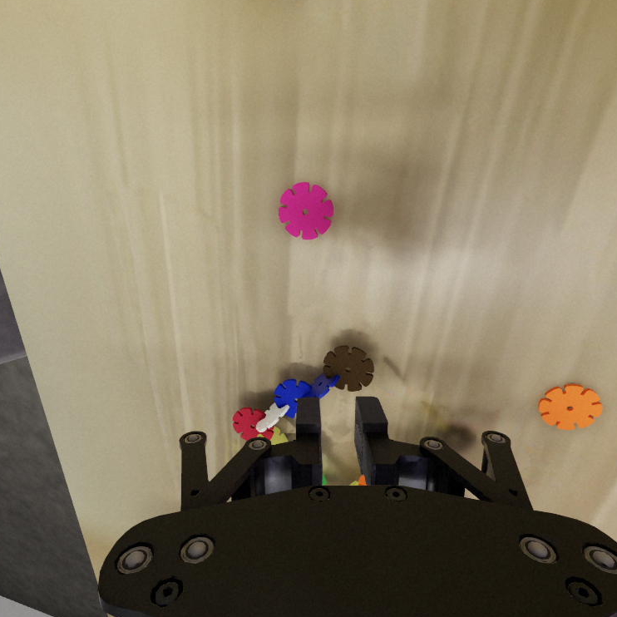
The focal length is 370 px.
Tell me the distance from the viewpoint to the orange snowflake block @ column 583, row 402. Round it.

22 cm.

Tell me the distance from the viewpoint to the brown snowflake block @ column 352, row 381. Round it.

24 cm.

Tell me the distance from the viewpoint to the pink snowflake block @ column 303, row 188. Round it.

21 cm.

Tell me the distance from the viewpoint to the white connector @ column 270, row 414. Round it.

27 cm.

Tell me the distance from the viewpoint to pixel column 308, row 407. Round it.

12 cm.

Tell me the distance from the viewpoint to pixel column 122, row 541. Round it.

7 cm.

